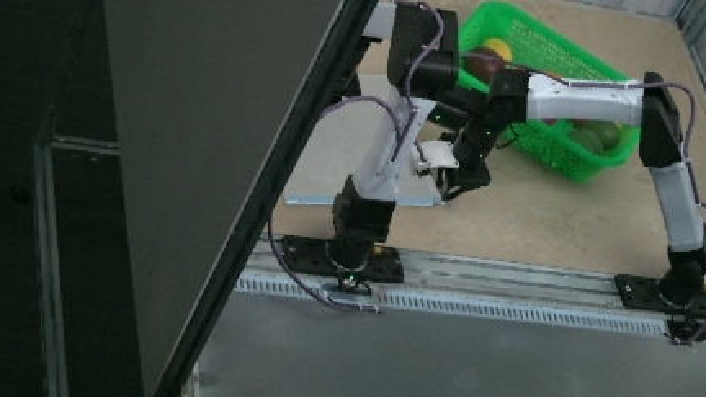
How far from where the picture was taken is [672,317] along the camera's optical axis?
306.2 cm

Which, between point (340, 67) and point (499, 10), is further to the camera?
point (499, 10)

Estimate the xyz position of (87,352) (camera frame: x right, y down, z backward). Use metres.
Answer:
(-0.529, 0.306, -3.596)

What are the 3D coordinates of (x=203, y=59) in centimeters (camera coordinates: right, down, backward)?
(-21.5, -20.0, -259.5)

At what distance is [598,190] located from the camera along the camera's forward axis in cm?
324.4

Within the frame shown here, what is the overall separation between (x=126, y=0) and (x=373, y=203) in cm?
60.8

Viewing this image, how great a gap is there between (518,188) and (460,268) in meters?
0.255

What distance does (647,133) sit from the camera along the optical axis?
2.819m

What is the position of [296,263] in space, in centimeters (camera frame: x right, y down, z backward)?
(-8.8, 10.3, -283.5)

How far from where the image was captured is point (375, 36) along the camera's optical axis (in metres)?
2.832

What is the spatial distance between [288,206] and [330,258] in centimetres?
13.1

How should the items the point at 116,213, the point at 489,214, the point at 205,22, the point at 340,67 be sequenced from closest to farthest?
the point at 340,67, the point at 205,22, the point at 489,214, the point at 116,213

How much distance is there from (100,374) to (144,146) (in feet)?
2.837

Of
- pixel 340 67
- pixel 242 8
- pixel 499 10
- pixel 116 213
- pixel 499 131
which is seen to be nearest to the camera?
pixel 340 67

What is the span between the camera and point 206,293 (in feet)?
8.084

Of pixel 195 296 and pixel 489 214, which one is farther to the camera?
pixel 489 214

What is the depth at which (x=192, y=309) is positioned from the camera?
2.514 meters

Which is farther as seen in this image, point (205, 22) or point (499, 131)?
point (499, 131)

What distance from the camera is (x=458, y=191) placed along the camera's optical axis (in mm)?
3019

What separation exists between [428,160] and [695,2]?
102.1cm

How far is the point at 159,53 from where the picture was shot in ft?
9.270

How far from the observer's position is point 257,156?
231.6 centimetres

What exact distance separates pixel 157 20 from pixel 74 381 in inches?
37.90
